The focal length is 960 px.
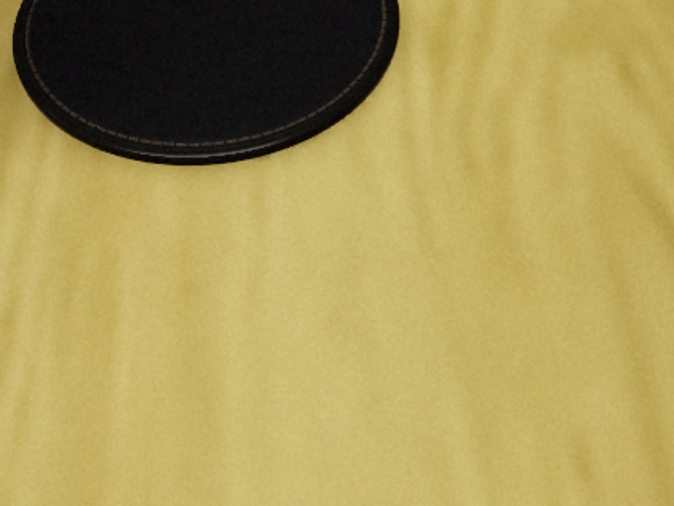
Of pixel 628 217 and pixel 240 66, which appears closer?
pixel 628 217

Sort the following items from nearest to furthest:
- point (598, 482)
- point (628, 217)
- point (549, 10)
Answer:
1. point (598, 482)
2. point (628, 217)
3. point (549, 10)

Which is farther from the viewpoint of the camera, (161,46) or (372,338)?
(161,46)

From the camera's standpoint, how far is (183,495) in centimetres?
19.9

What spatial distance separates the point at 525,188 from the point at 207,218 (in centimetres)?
8.2

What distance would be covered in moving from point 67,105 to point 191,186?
0.04 meters

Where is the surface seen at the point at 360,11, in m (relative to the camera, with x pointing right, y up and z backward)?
(0.007, 0.071, -0.282)

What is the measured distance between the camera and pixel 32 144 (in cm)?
25.7

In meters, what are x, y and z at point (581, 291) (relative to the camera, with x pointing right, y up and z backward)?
(0.057, -0.009, -0.229)

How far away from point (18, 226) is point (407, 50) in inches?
4.73

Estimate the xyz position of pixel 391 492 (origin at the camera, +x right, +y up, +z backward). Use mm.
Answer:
(11, -49, -199)

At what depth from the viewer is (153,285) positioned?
0.23m

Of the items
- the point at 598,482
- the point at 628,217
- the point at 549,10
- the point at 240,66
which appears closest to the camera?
the point at 598,482

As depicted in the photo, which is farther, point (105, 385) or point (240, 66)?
point (240, 66)

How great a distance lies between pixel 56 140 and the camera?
25.7cm

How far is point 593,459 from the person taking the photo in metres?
0.20

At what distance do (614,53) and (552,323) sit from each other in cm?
9.6

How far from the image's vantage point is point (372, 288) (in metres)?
0.23

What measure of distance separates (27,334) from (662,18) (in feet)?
0.66

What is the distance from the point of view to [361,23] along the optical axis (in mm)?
279

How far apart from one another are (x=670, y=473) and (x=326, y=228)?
0.10 m

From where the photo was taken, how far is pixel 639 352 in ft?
0.72

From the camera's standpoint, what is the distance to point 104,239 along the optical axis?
238 mm
